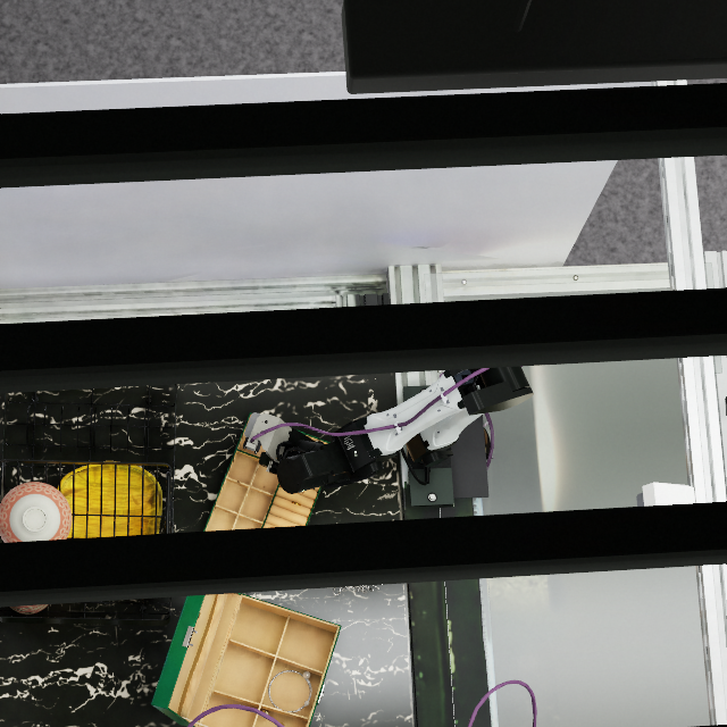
- Checking: how far is the spot at x=69, y=411 from my camera right now (feet)? Digits only.
= 14.0
- Tell me which of the spot at x=100, y=66 and the black wire dish rack at pixel x=149, y=399 sits nearer to the lens.
= black wire dish rack at pixel x=149, y=399
- how far away is the spot at x=94, y=612 from the camera in this shot
(in feet) Digits only.
= 13.6
